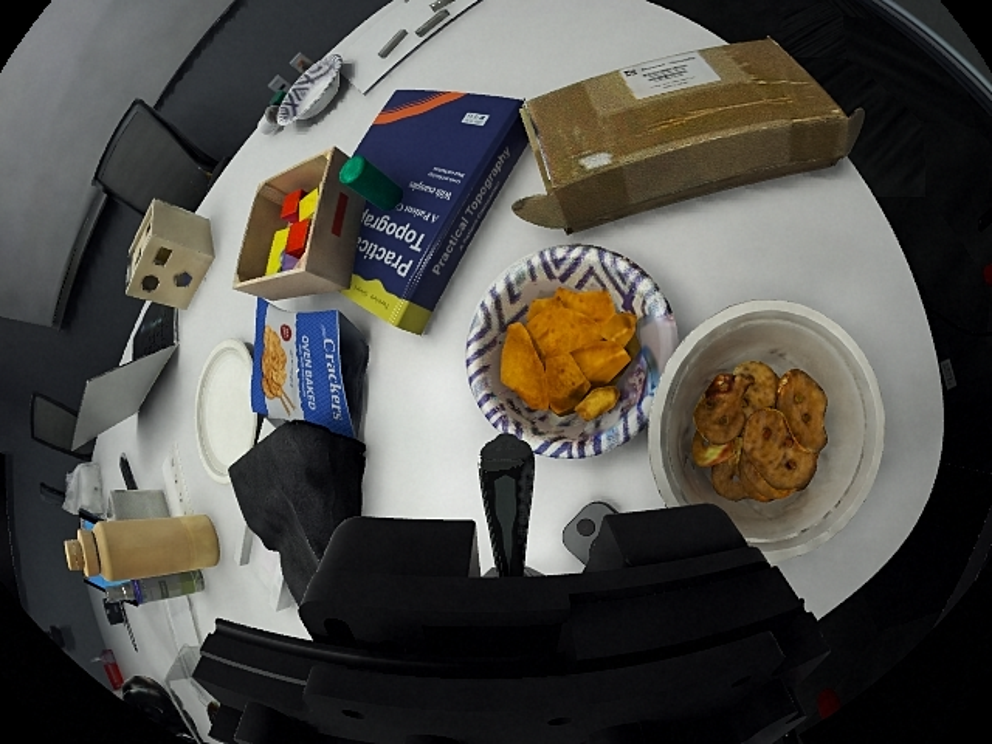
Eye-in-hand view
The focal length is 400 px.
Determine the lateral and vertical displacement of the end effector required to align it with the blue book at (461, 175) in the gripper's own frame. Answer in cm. left: 3.1 centimetres, up: 17.8 centimetres
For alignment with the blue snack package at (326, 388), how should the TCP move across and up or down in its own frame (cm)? left: 16.9 centimetres, down: 1.7 centimetres
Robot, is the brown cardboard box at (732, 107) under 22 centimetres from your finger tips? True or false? false
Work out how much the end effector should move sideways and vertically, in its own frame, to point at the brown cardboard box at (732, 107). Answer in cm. right: 17.0 centimetres, up: 23.6 centimetres
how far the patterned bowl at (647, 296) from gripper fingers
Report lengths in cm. 19.2 centimetres
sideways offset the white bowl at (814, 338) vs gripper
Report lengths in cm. right: 19.2 centimetres
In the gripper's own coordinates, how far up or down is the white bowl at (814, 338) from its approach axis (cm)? up: 8.2 centimetres
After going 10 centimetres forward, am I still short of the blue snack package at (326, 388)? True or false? true
